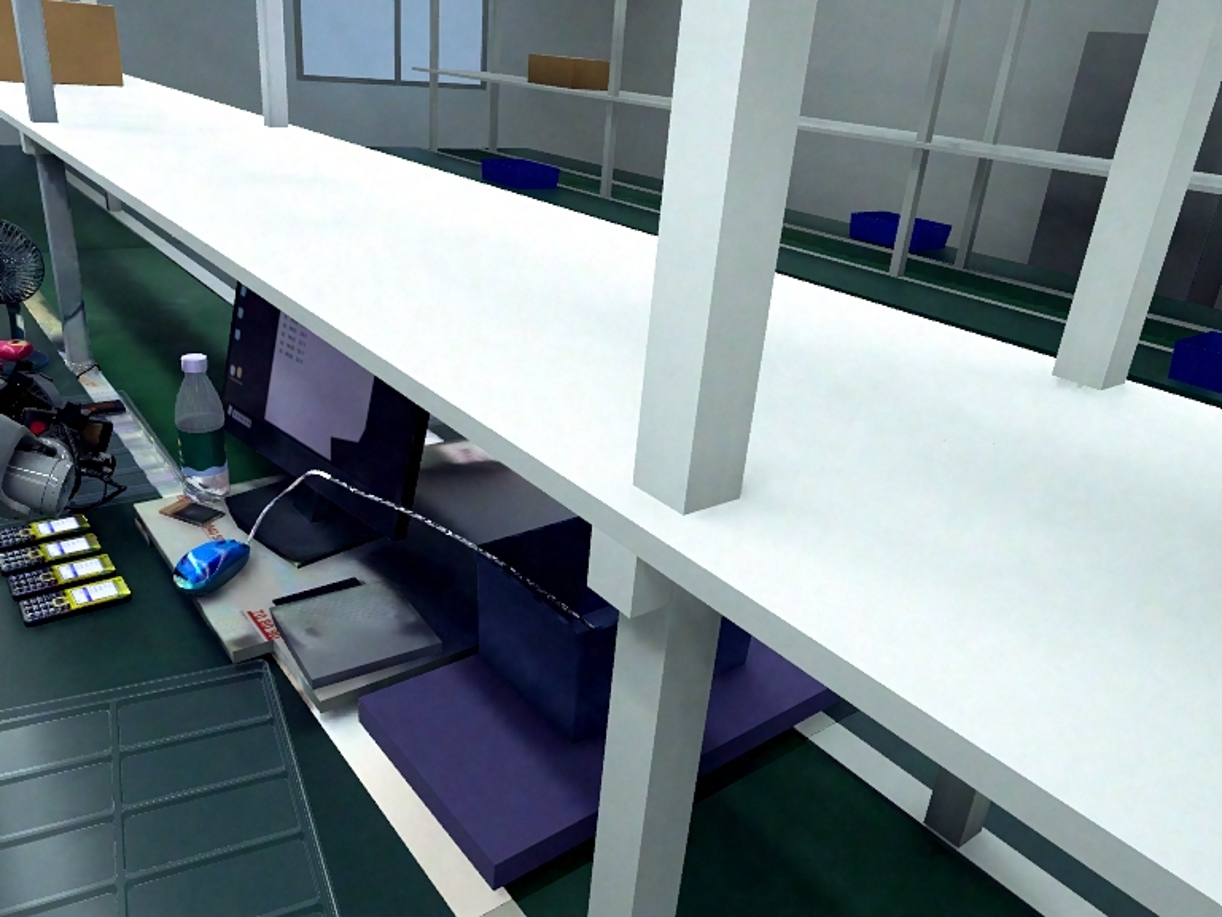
The length of the clear water bottle seen at (194,427) is about 21 centimeters.
The actual length of the blue mouse seen at (218,565) is close to 11 centimeters.
Relative to the camera, the grey desk fan seen at (11,265) sits at a depth of 201 centimeters.
Between the clear water bottle seen at (194,427) and the flat grey box seen at (346,623), the distance is 45 centimeters.
